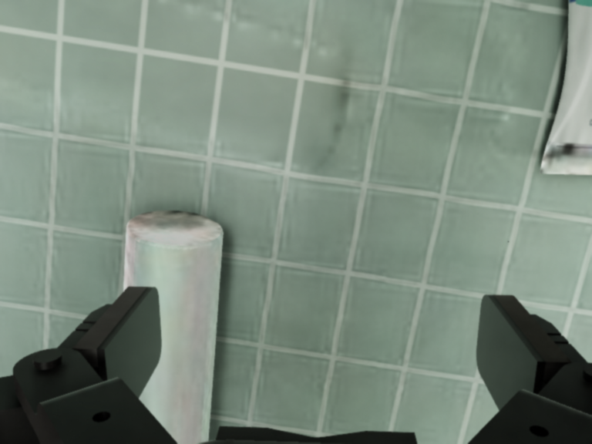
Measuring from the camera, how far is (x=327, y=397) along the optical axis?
0.297 meters

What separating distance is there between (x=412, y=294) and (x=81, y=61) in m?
0.198

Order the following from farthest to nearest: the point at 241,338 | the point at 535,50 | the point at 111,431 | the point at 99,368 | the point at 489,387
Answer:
the point at 241,338, the point at 535,50, the point at 489,387, the point at 99,368, the point at 111,431

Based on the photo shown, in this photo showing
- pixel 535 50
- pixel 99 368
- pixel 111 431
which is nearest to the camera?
pixel 111 431

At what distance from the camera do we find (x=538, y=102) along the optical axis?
0.256 m

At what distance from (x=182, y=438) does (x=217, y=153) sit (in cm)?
13.7

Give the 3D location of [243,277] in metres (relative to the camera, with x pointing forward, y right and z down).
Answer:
(0.282, -0.027, 0.028)

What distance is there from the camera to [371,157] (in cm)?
26.5

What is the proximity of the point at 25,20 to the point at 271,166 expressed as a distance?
0.438 feet

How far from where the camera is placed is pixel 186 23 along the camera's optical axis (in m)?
0.254

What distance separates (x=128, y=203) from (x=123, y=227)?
0.013 meters

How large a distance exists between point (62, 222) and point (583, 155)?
0.254 meters

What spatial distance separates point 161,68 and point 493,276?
192 millimetres

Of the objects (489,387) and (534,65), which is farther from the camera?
(534,65)

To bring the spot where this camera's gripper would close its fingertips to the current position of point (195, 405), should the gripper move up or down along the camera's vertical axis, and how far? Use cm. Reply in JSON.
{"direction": "down", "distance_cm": 6.1}

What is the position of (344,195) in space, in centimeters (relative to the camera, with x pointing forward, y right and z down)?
(27.0, 2.4, -1.3)

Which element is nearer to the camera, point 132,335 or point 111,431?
point 111,431

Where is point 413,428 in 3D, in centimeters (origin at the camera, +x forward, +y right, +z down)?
(29.9, 6.4, 11.2)

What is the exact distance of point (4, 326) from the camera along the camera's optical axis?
0.294 metres

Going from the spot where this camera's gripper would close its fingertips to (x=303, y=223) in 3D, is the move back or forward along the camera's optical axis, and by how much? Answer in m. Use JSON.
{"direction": "forward", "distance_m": 0.122}

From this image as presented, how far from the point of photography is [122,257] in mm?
282

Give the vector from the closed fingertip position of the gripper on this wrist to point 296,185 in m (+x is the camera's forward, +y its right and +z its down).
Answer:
(0.117, -0.006, -0.044)

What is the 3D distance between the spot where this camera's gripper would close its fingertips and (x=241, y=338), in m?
0.146

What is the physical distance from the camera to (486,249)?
0.274 metres

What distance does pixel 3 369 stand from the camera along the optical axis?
0.300 metres

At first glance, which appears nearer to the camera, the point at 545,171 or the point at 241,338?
the point at 545,171

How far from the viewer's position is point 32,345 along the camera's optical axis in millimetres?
296
